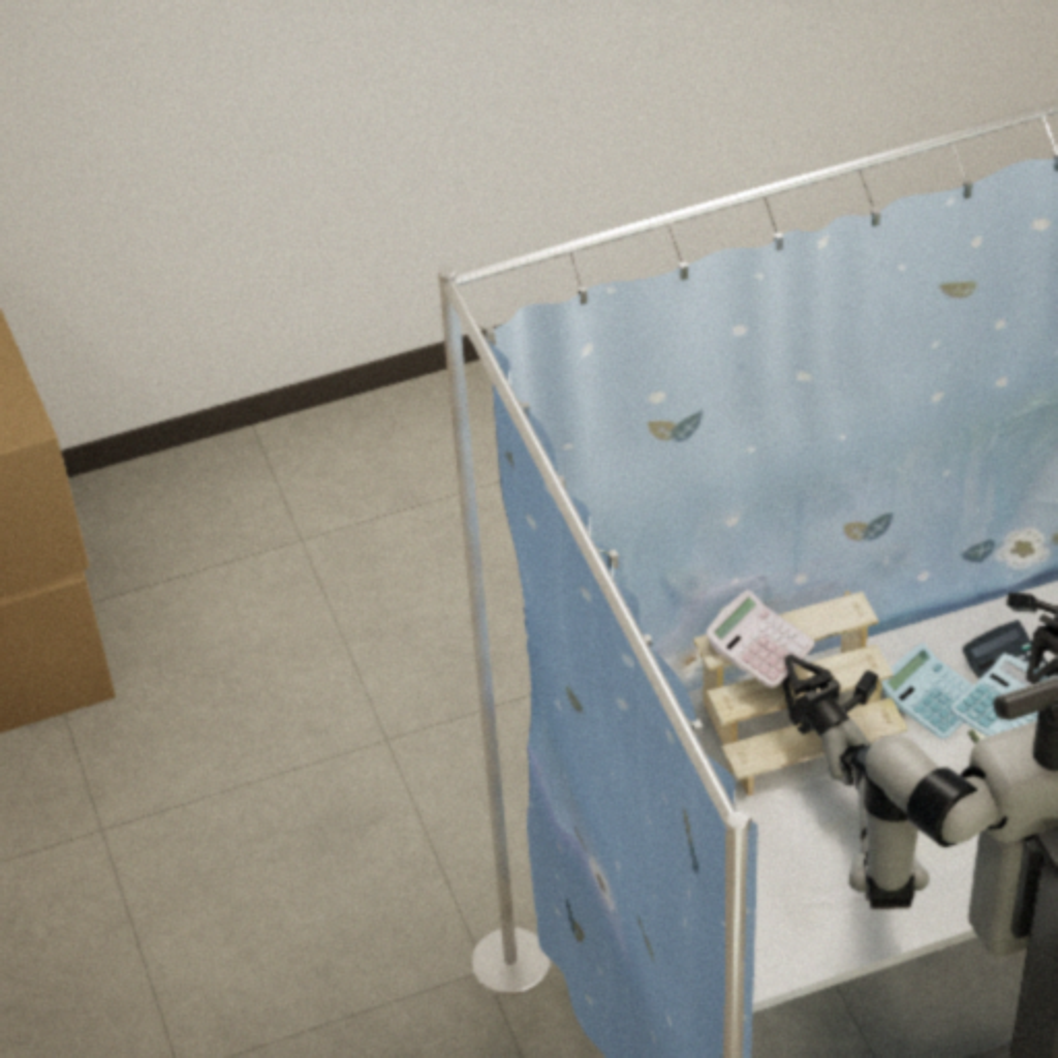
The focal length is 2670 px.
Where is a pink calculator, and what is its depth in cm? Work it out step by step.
Pixel: (763, 639)
Edge pixels: (721, 612), (785, 661)
Size in the image = sqrt((785 - 721)^2 + (661 - 612)^2) = 81 px
Real size: about 13.1 cm
Depth = focal length * real size / size in the image = 2670 * 13.1 / 81 = 431.8 cm
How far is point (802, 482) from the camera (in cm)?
428.0
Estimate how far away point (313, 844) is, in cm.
527.7
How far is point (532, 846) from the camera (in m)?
4.67
